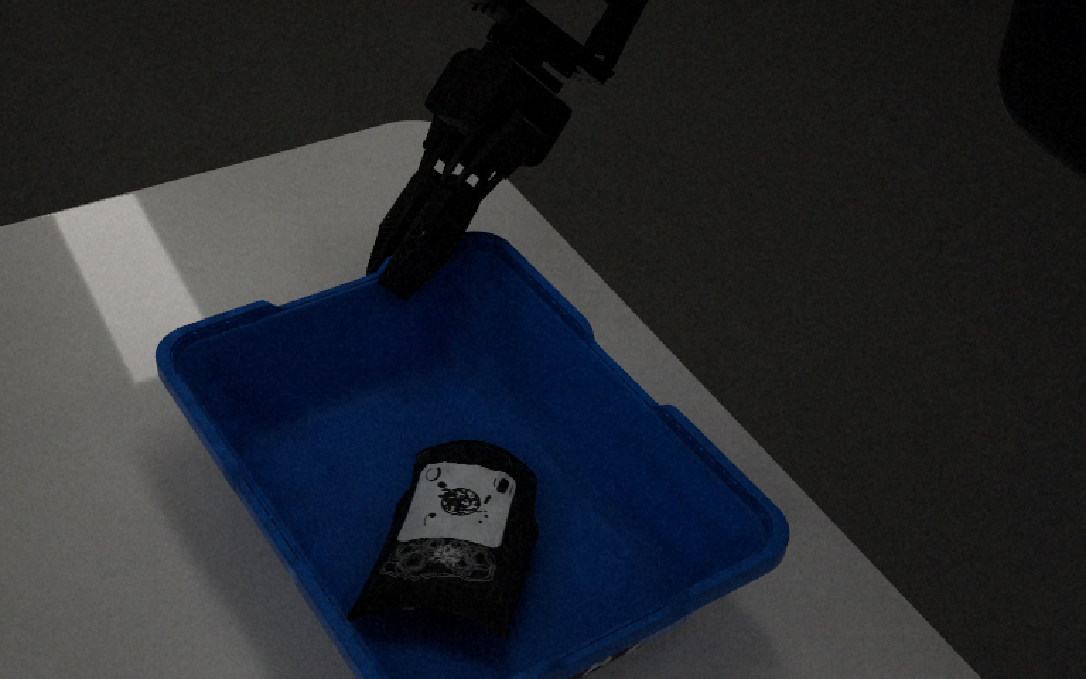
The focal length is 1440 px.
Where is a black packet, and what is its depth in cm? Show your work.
Location: (430, 558)
Edge pixels: (391, 524), (530, 565)
Span in pixels = sqrt((530 - 391)**2 + (565 - 524)**2) = 145 px
Actual span ~ 8.2 cm
Depth = focal length * actual span / span in pixels = 1440 * 8.2 / 145 = 81.4 cm
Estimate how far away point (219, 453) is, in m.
0.777
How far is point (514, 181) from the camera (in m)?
2.419
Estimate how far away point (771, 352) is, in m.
2.114
